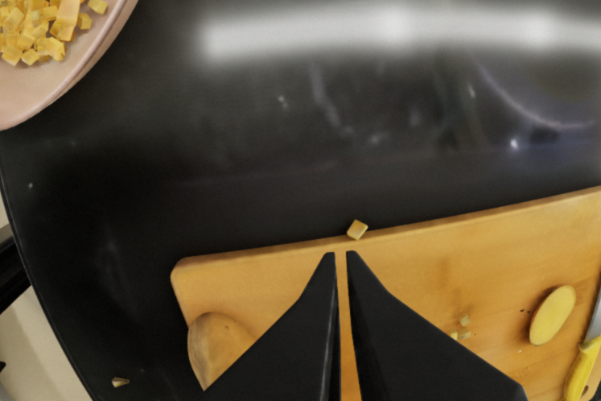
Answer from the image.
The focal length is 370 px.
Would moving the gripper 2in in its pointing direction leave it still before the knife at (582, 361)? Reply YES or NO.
NO
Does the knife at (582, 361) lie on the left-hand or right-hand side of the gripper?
The knife at (582, 361)? right.
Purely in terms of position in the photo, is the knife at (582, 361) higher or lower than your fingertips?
In the photo, the knife at (582, 361) appears lower than the fingertips.
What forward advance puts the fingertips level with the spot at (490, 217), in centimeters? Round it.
It's 7cm.
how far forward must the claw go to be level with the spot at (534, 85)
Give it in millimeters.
Looks like 96mm.
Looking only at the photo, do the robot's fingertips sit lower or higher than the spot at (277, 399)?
The robot's fingertips are higher in the photo.
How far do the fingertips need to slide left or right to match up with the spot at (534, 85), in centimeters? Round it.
Something like 12cm to the right.
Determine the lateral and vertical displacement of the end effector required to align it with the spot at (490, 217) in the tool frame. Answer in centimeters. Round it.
Go 9cm to the right and 3cm down.
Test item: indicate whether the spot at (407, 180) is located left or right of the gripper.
Should be right.
